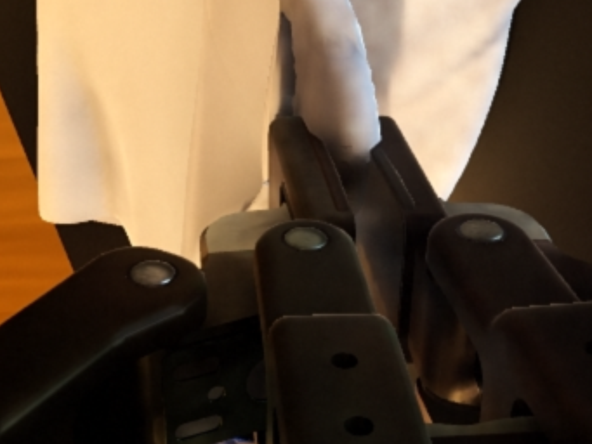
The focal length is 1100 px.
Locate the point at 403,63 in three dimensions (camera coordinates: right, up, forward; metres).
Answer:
(0.030, 0.045, 0.313)

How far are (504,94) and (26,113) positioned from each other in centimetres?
15.5

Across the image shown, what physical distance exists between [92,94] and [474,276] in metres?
0.224

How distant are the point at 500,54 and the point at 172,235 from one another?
0.104 meters

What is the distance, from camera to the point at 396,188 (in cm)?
14.7

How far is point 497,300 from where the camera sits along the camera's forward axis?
0.119 metres

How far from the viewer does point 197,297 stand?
0.390 ft

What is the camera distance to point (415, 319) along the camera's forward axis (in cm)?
14.3

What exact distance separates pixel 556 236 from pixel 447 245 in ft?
0.802

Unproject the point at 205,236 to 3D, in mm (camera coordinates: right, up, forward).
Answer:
(-11, -2, 139)

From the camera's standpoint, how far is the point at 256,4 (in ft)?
0.594

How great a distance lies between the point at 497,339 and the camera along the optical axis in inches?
4.41

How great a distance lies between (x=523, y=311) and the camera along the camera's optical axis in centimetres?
11.0

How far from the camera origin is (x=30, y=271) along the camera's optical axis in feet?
5.030

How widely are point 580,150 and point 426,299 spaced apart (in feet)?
0.715

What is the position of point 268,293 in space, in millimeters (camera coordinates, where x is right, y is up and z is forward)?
(-3, -8, 118)

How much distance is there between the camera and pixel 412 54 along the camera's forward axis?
0.311m
